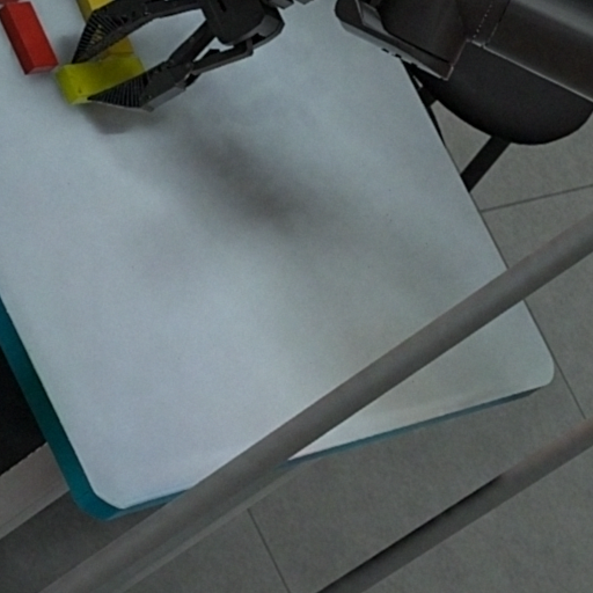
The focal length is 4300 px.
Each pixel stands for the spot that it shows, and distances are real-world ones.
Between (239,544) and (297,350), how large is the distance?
38.59 inches

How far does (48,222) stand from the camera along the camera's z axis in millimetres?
3479

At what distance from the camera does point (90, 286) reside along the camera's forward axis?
11.407 ft

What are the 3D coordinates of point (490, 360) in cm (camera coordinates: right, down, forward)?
(17.0, 5.6, 376.6)

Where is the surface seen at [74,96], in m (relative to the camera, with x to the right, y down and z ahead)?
(-0.183, -0.165, 3.554)

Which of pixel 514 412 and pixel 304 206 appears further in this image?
pixel 514 412

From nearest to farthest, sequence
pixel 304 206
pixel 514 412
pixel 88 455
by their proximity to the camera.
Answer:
pixel 88 455 → pixel 304 206 → pixel 514 412

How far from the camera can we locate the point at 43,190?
3.494m

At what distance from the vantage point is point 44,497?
3.487 meters

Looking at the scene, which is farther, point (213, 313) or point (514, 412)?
point (514, 412)

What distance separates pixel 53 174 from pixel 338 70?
400 millimetres

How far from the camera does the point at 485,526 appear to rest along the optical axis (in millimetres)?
4835

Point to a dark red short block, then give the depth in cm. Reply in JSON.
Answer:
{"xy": [21, 37], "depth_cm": 354.0}

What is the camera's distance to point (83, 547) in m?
4.406

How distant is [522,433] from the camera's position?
495.4 cm

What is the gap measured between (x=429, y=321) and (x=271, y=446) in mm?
592

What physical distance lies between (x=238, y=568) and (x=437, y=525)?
59.4cm

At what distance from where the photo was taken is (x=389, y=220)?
3766 mm
